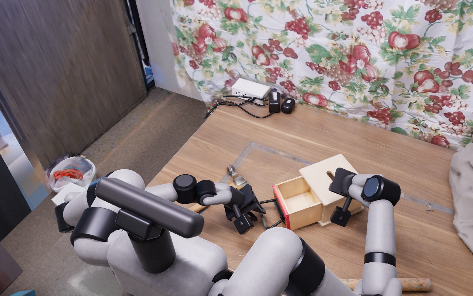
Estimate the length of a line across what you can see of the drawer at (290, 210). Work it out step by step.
Physical size ≈ 14.2 cm
Opposite edges: (281, 182), (297, 228)
Apparent size = √((297 - 281)² + (228 - 182)²) = 49 px
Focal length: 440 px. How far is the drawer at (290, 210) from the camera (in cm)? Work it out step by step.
Depth = focal length × physical size / apparent size = 440 × 14.2 / 49 = 127.5 cm
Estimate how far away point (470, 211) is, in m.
1.258
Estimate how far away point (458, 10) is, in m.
1.191
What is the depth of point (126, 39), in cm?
287.2
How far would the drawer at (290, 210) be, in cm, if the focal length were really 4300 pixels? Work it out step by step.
Depth = focal length × physical size / apparent size = 4300 × 14.2 / 49 = 1246.1 cm
